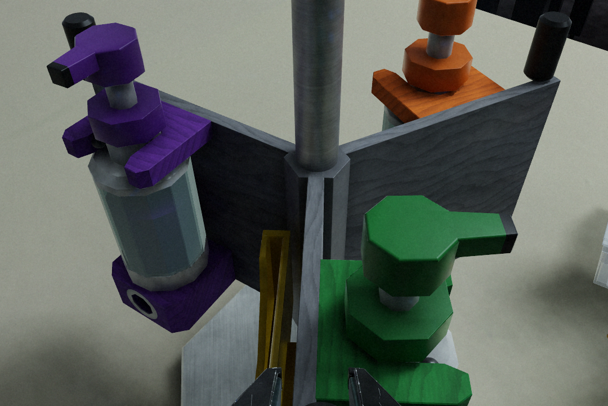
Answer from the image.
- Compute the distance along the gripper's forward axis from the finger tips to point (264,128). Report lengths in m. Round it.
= 0.40
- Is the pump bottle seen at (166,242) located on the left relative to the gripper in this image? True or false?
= True.
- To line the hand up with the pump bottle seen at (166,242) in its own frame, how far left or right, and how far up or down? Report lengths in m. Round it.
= 0.06 to the left and 0.04 down
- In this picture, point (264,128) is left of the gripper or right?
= left
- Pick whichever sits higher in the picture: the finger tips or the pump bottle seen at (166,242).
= The pump bottle seen at (166,242).
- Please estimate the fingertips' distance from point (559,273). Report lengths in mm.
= 325
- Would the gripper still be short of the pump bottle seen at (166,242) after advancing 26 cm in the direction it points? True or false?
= False.
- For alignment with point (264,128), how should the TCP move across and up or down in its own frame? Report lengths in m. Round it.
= 0.05 to the left and 0.10 down
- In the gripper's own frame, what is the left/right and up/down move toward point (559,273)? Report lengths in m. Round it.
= 0.18 to the right and 0.14 down
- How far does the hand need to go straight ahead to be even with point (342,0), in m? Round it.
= 0.08
